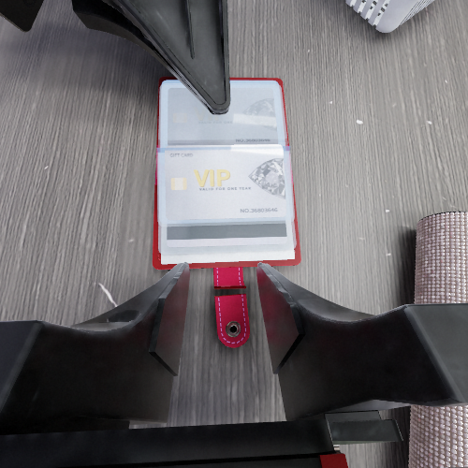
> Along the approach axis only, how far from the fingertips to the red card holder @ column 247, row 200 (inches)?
About 1.9 in along the axis.
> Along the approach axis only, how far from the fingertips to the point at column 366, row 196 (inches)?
About 2.4 in along the axis.
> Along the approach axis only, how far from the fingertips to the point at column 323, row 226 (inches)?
About 1.5 in along the axis.
